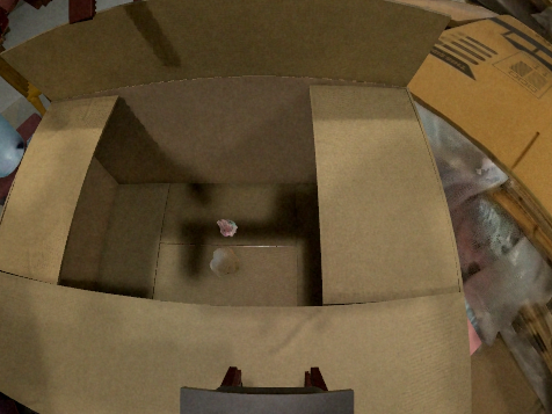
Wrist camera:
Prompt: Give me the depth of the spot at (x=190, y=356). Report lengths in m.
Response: 0.173 m

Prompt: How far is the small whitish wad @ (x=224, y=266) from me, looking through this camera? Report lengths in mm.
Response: 424 mm

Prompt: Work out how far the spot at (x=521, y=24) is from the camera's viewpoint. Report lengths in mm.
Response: 555 mm

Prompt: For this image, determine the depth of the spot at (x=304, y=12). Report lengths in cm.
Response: 20.3 cm

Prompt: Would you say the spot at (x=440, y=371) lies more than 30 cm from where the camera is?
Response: no

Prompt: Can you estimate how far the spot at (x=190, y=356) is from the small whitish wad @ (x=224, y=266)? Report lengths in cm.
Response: 25.2 cm

